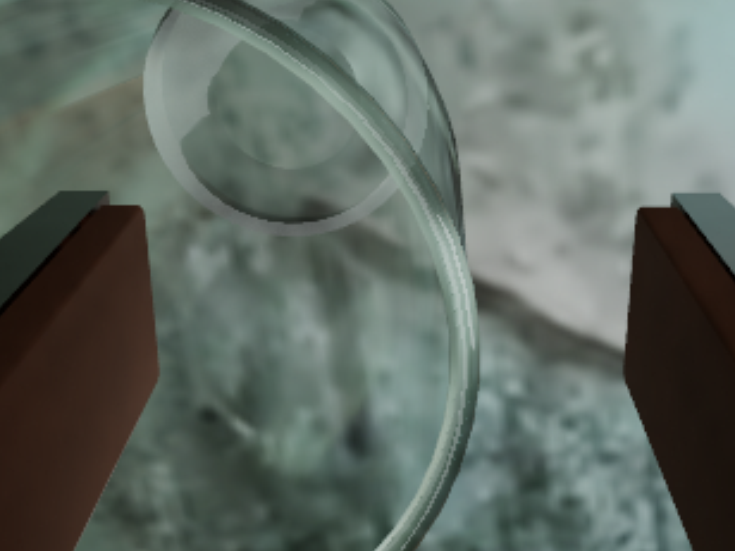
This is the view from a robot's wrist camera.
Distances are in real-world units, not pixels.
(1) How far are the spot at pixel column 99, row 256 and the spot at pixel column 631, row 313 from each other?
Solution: 1.6 inches
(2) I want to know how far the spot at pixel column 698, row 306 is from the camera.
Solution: 2.4 inches
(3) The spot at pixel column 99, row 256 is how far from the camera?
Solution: 2.8 inches
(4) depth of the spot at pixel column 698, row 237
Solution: 2.8 inches
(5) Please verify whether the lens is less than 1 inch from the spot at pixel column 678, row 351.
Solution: no
